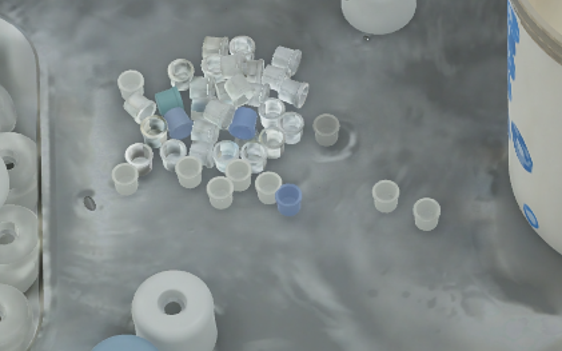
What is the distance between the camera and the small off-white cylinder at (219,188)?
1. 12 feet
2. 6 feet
2.
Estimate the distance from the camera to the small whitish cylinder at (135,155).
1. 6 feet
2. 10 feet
1.
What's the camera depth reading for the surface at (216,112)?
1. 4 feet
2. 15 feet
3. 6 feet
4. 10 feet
3.
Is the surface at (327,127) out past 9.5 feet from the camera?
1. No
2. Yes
1.
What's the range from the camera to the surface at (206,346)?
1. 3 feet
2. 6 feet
2.
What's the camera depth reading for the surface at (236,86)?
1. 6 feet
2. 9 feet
1.
